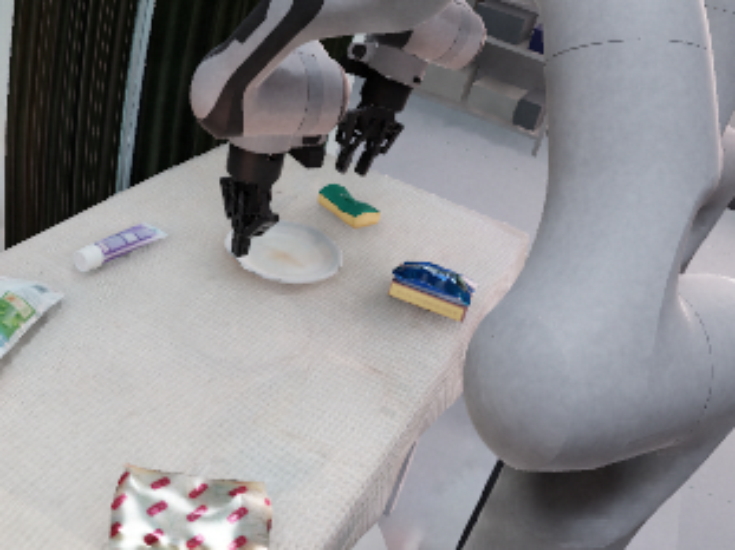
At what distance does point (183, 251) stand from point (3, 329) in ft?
1.09

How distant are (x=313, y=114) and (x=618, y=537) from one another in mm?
551

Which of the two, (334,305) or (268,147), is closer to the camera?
(268,147)

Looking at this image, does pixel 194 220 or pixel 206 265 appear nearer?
pixel 206 265

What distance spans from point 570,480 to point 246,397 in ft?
1.49

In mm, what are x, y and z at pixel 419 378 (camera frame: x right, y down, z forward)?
(65, 132, 949)

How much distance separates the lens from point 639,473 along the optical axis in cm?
47.3

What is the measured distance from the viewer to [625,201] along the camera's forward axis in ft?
1.31

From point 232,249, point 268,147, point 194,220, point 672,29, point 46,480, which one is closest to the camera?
point 672,29

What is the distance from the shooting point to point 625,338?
1.241 ft

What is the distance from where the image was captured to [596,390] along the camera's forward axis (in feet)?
1.21

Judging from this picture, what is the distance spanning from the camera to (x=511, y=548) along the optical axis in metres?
0.50

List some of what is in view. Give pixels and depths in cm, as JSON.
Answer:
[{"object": "foil packet", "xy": [145, 522], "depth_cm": 62.7}]

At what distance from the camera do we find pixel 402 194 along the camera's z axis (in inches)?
55.30

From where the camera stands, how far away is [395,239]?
1.25 meters

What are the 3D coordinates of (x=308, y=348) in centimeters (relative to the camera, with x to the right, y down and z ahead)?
(-7.5, 9.2, 95.2)

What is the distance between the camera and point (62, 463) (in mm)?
698

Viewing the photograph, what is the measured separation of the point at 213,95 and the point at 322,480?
0.42m
